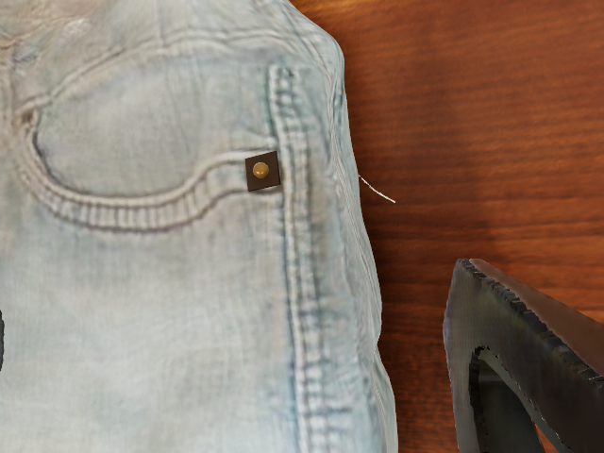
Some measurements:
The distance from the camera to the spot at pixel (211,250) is 14.6 cm.
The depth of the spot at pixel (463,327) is 7.7 cm.
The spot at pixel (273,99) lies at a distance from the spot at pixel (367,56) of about 5.2 cm.
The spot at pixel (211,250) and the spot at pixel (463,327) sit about 8.3 cm from each other.
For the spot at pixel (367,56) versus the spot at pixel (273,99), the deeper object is the spot at pixel (367,56).
